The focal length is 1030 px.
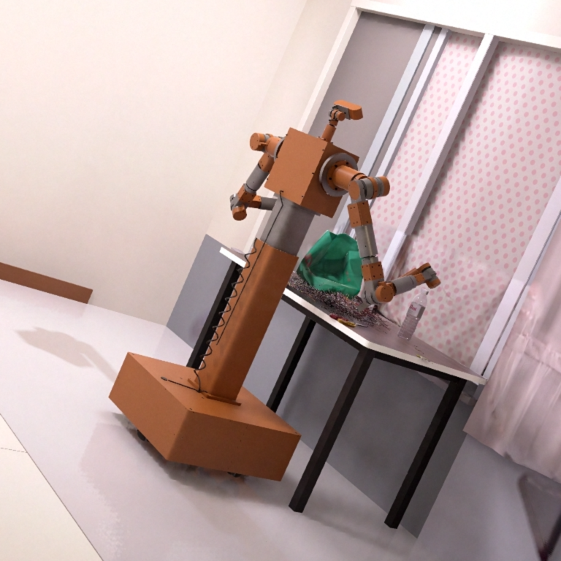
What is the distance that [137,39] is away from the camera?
559.0cm

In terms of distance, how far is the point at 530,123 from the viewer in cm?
454.5

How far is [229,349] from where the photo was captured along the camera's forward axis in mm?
4012

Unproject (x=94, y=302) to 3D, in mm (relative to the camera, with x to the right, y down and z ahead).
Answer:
(-1082, 130, 5986)

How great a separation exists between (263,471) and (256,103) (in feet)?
9.031

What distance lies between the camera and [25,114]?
212.66 inches

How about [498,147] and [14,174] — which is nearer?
[498,147]

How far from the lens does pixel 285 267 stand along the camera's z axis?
401.8 centimetres

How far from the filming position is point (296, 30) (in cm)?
606.0

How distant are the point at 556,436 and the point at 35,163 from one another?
3.116 metres

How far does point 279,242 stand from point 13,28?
2.161 m

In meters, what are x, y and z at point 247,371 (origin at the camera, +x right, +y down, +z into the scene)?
(-0.132, 0.362, 4.089)

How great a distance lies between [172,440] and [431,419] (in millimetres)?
1255

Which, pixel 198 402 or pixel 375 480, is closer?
pixel 198 402

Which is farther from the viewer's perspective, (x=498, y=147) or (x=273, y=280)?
(x=498, y=147)

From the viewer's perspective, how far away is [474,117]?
4833 mm

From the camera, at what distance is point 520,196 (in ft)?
14.750
